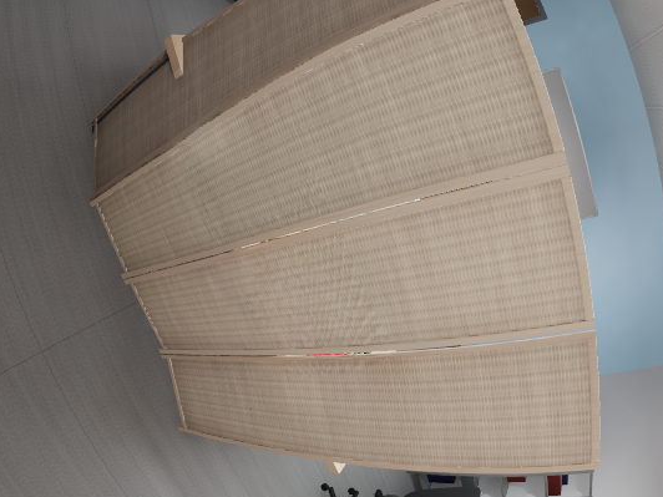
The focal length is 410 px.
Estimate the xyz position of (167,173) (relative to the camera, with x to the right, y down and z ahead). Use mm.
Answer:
(-565, -255, 1323)

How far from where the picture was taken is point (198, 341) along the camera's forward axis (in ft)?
5.349

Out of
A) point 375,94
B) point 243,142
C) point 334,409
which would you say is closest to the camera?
point 375,94

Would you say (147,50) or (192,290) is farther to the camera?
(147,50)

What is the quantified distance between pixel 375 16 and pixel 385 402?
1.060m

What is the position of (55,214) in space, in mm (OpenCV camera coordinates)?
(-1198, -138, 1502)

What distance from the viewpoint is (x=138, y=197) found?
4.771 feet

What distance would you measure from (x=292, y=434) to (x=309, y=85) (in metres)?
1.176

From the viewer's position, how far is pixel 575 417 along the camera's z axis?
0.874m

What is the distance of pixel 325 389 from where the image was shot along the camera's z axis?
51.41 inches

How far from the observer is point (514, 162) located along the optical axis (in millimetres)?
811

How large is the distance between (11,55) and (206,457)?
2213mm

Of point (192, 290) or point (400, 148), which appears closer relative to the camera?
point (400, 148)

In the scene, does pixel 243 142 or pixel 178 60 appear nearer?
pixel 243 142

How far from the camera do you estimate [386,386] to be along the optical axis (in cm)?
118.0

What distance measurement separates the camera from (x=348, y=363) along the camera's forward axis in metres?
1.252

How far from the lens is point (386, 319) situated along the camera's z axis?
1.130 meters

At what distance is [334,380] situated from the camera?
1.285 metres

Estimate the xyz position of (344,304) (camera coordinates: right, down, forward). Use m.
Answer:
(0.038, 0.162, 1.180)

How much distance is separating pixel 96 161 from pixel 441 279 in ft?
5.109

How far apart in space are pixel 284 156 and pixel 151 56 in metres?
1.579

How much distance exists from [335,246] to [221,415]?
1.009 metres

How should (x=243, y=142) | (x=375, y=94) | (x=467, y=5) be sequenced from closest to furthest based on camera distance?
(x=467, y=5)
(x=375, y=94)
(x=243, y=142)
